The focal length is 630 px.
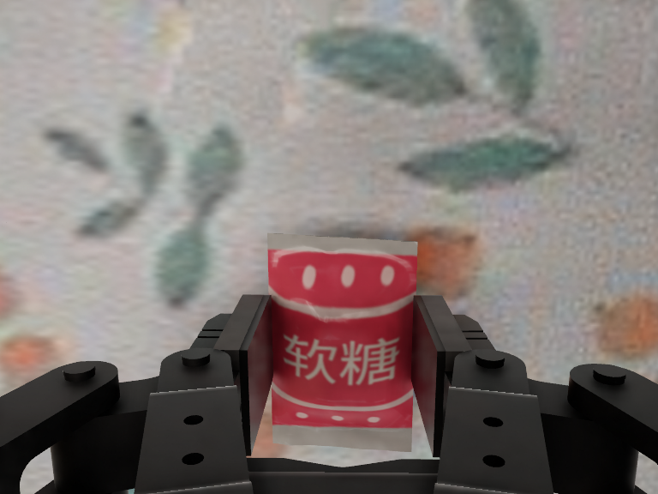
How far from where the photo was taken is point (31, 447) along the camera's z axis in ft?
0.29

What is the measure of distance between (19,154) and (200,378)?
0.11 meters

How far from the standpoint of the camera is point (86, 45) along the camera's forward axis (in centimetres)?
16.9

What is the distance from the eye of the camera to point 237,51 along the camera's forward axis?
0.554 ft

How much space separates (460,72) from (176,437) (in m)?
0.13

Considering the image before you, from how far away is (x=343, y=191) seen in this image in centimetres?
17.7

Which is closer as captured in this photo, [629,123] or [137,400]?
[137,400]

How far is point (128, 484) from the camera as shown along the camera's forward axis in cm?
10.6

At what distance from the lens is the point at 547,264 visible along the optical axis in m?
0.18

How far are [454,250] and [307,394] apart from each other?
61mm

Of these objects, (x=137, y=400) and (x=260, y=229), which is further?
(x=260, y=229)

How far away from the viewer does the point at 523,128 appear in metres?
0.17

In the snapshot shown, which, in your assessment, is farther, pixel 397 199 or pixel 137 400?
pixel 397 199

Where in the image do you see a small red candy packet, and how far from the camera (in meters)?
(355,396), 0.150 meters

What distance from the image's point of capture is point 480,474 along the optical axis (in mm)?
69

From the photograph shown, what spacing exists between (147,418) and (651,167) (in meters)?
0.15

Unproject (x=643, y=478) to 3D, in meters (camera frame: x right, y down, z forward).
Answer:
(0.098, 0.072, 0.197)

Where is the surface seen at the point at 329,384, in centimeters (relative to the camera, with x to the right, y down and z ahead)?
(0.0, 3.2, 15.0)
